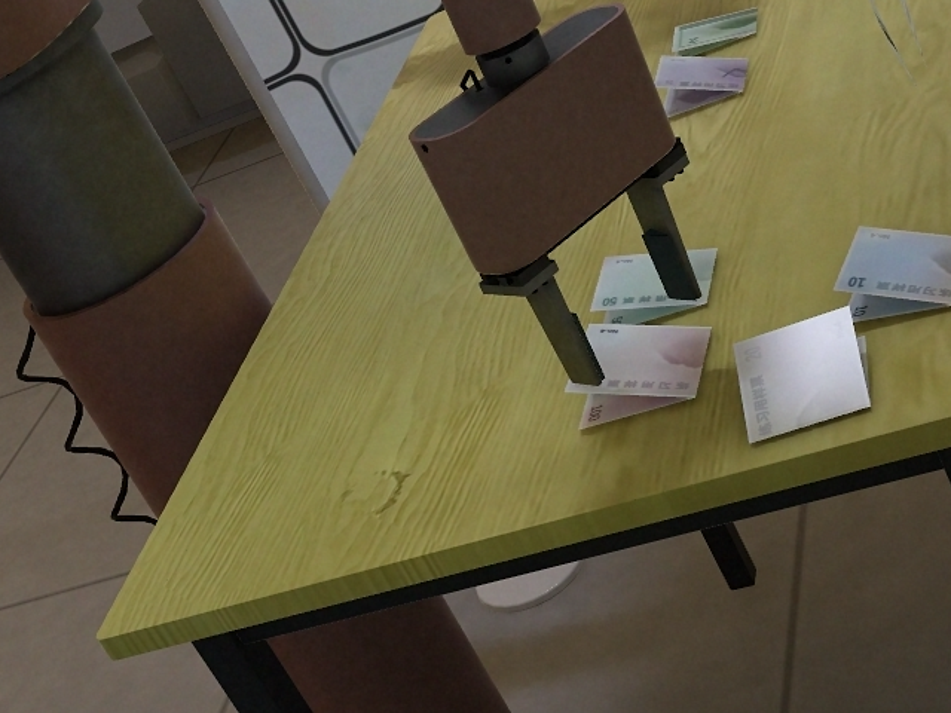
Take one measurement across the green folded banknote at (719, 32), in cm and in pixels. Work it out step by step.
Physical size ≈ 6.7 cm
Edges: (673, 44), (756, 23)
Size in pixels = √((756 - 673)² + (44 - 23)²) = 86 px
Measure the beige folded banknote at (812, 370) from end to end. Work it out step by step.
Physical size ≈ 7.1 cm
Edges: (741, 392), (866, 354)
Size in pixels = √((866 - 741)² + (392 - 354)²) = 131 px
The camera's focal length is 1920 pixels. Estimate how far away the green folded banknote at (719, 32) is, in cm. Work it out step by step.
Depth = focal length · physical size / size in pixels = 1920 · 6.7 / 86 = 149.6 cm
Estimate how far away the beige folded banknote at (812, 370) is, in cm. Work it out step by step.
Depth = focal length · physical size / size in pixels = 1920 · 7.1 / 131 = 104.1 cm
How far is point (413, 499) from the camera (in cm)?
114.4
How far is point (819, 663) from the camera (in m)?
2.037
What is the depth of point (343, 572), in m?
1.111
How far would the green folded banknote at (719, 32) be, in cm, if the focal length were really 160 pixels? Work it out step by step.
Depth = focal length · physical size / size in pixels = 160 · 6.7 / 86 = 12.5 cm
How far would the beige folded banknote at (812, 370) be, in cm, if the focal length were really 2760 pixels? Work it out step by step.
Depth = focal length · physical size / size in pixels = 2760 · 7.1 / 131 = 149.6 cm
